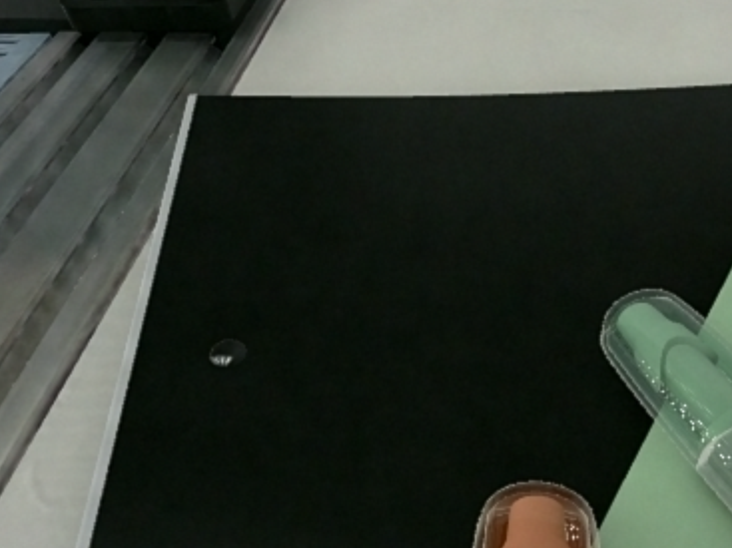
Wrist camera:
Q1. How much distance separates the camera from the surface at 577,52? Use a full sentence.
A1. The surface at 577,52 is at a depth of 30.2 cm.

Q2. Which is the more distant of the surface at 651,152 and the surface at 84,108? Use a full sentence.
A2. Of the two, the surface at 651,152 and the surface at 84,108, the farther is the surface at 84,108.

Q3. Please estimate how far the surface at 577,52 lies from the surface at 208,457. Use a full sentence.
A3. The direct distance between the surface at 577,52 and the surface at 208,457 works out to 21.9 cm.

